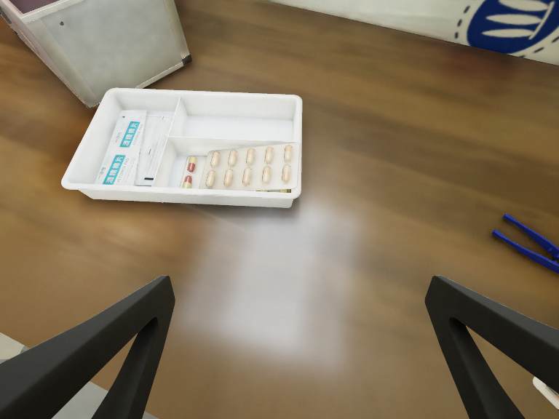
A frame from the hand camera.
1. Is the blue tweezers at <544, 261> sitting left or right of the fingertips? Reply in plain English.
To line up with the blue tweezers at <544, 261>, the gripper must shift right.
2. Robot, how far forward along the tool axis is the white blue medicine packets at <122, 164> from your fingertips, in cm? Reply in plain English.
The approach-axis offset between the TCP and the white blue medicine packets at <122, 164> is 21.5 cm.
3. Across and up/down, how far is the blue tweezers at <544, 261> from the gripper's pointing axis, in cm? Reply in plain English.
The sideways and vertical offset from the gripper's axis to the blue tweezers at <544, 261> is 24.9 cm right and 9.2 cm down.
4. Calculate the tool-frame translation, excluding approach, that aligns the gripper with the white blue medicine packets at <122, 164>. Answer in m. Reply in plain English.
To line the gripper up with the white blue medicine packets at <122, 164> in its own frame, it should move 0.185 m left and 0.022 m down.
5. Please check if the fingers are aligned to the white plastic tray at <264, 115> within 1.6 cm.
No.
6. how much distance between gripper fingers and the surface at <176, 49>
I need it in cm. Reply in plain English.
The gap between the jaw tips and the surface at <176, 49> is about 40.4 cm.
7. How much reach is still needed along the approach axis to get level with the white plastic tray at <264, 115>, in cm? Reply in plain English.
In the pointing direction, the distance still to close between the jaws and the white plastic tray at <264, 115> is 28.6 cm.
